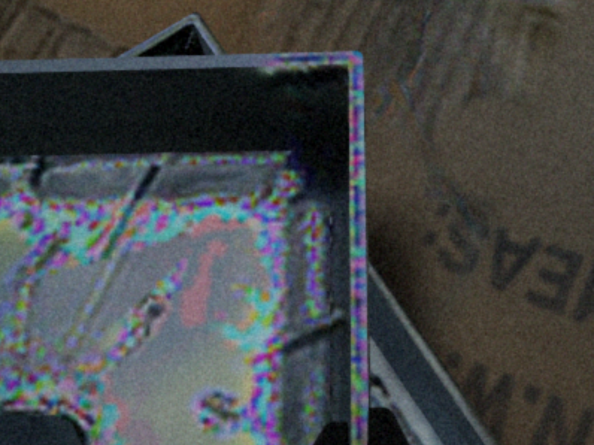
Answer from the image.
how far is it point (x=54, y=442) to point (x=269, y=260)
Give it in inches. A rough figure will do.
3
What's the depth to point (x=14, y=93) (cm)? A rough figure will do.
14
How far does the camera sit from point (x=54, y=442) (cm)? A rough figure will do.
18
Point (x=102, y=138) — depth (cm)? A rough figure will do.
15
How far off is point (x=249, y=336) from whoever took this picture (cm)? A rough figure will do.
14
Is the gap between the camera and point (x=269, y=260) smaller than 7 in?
yes
